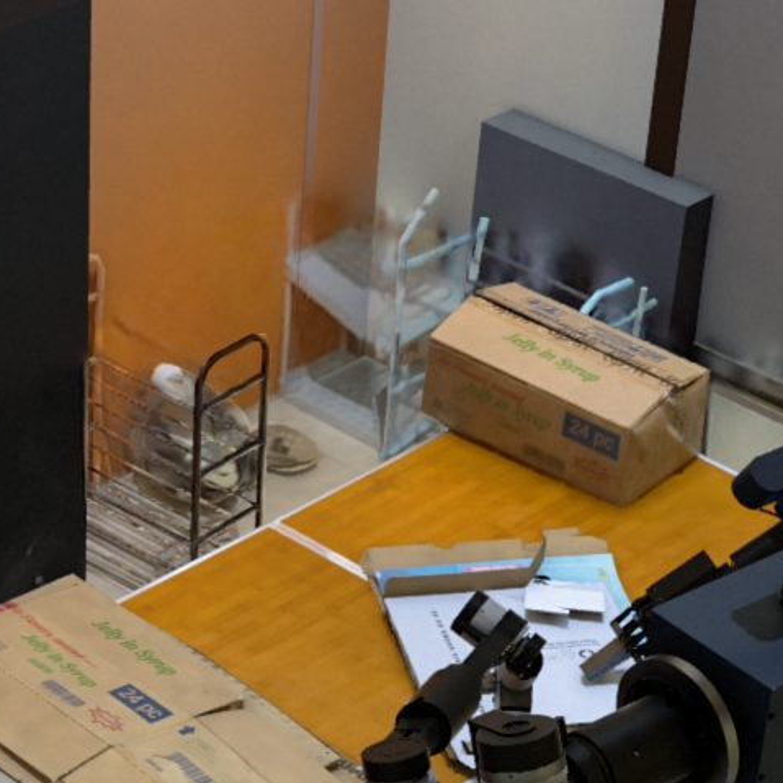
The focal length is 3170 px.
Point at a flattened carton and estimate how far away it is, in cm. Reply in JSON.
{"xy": [147, 706], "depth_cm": 400.6}
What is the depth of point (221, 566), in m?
4.38
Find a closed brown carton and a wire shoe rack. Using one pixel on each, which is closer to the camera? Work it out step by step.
Closed brown carton: pixel (569, 422), depth ~ 452.3 cm
Wire shoe rack: pixel (196, 427), depth ~ 528.2 cm
Comparison: 452.3 < 528.2
Answer: closed brown carton
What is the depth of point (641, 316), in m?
5.47
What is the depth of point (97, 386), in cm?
567.9
